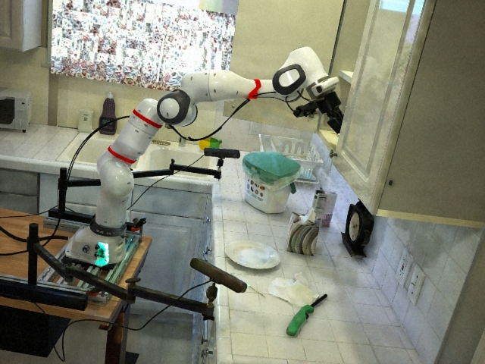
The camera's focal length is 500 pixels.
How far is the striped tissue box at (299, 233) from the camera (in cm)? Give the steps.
True size ~ 12.0 cm
Endpoints: (288, 231), (317, 237)
Size in pixels = sqrt((317 - 288)**2 + (237 - 231)**2) = 30 px
Depth = focal length * true size / size in pixels = 500 * 12.0 / 30 = 200.0 cm
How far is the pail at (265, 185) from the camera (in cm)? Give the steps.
True size ~ 29.6 cm
Endpoints: (258, 209), (276, 152)
Size in pixels = sqrt((276 - 258)**2 + (209 - 152)**2) = 60 px
Depth = focal length * true size / size in pixels = 500 * 29.6 / 60 = 246.7 cm
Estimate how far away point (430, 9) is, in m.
1.10
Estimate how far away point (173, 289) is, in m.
2.85
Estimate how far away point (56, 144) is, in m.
2.77
